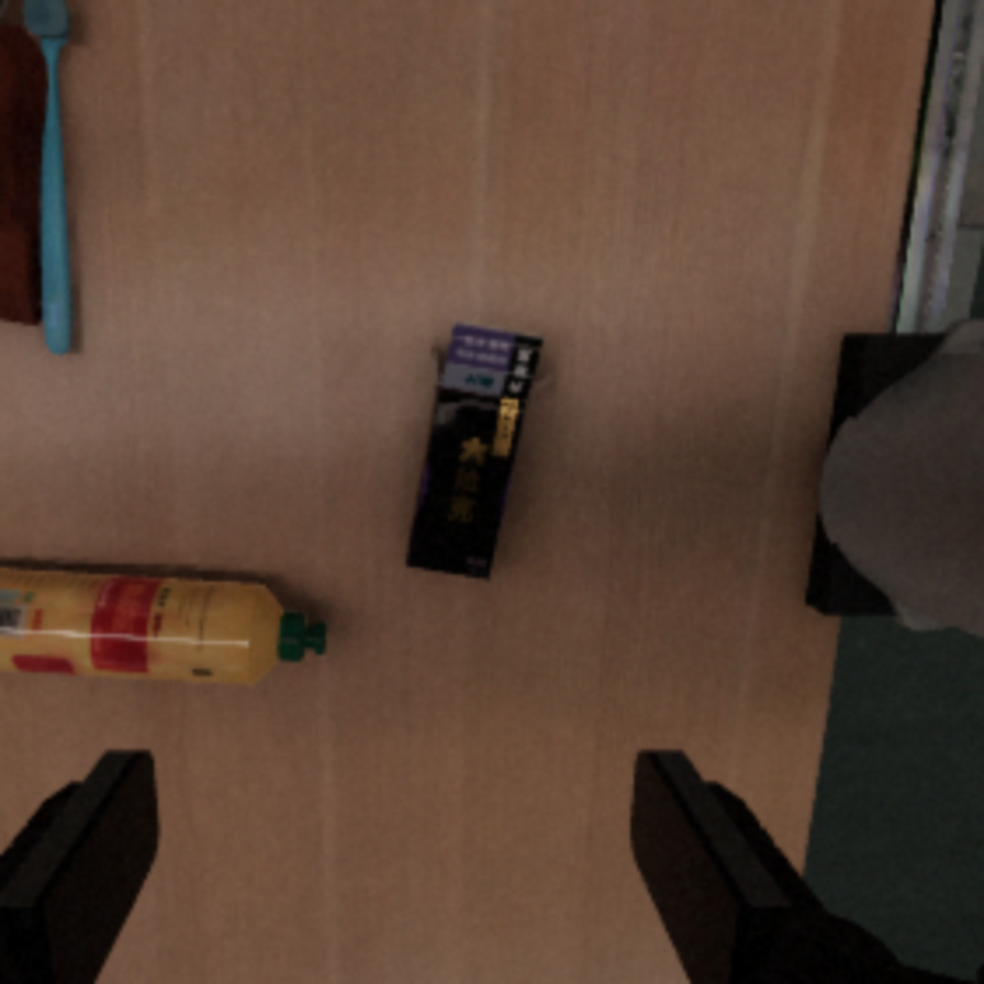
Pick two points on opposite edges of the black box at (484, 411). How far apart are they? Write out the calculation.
True span ≈ 14.3 cm
Endpoints: (458, 573), (499, 325)
Span in pixels = √((499 - 458)² + (573 - 325)²) = 251 px
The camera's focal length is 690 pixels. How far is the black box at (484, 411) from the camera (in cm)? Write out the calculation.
Depth = focal length · true span / span in pixels = 690 · 14.3 / 251 = 39.3 cm
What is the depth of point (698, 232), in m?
0.396
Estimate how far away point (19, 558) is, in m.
0.435
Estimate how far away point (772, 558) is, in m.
0.441
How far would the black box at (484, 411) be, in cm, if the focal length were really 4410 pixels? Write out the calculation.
Depth = focal length · true span / span in pixels = 4410 · 14.3 / 251 = 251.2 cm
